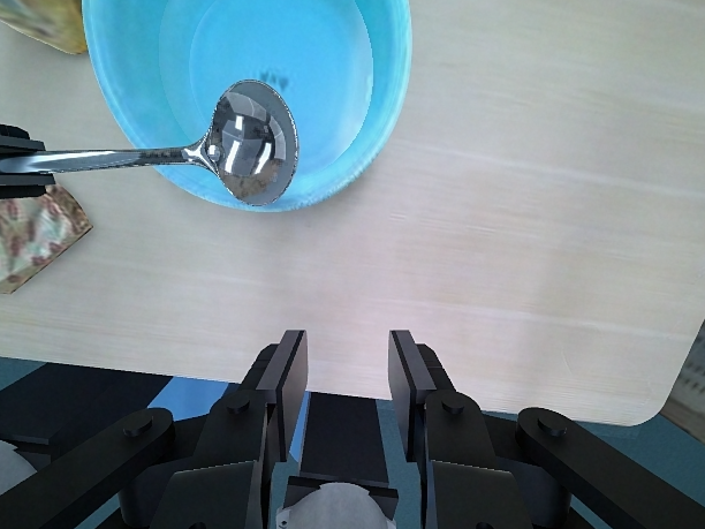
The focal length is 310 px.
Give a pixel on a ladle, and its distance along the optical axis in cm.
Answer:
(256, 168), 21.4 cm

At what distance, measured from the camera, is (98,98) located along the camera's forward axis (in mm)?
330

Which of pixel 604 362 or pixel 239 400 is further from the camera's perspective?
pixel 604 362

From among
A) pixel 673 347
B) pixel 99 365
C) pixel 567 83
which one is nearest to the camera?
pixel 567 83

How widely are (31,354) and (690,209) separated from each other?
0.865 m

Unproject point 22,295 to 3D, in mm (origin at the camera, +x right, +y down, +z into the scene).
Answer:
(-412, 39, 378)

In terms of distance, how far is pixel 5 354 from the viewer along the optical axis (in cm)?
39.5

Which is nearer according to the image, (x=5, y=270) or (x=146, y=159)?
(x=146, y=159)

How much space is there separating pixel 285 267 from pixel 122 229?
0.196 m

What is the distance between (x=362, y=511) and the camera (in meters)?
0.434

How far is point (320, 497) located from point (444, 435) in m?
0.494

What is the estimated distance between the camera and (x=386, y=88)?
275mm

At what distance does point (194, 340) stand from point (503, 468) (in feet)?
1.379

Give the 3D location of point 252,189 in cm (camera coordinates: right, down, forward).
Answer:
(-6.9, -5.1, 21.0)

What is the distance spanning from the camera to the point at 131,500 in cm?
5.9

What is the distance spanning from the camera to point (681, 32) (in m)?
0.338

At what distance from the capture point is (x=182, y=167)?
277mm

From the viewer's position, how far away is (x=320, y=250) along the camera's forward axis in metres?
0.379
